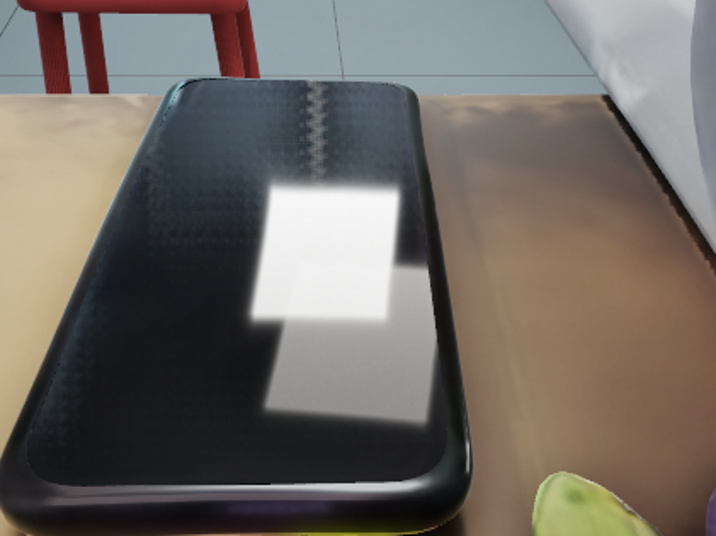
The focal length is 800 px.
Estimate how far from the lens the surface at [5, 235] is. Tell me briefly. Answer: Roughly 0.213 m from the viewpoint.
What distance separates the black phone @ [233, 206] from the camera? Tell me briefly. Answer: That's 0.200 m.
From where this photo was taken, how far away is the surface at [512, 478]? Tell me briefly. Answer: 0.158 m or so.
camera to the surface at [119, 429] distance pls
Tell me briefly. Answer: It's roughly 0.141 m from the lens.
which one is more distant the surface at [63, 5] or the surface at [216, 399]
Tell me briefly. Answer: The surface at [63, 5] is further away.
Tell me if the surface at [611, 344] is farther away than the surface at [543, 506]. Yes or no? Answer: yes
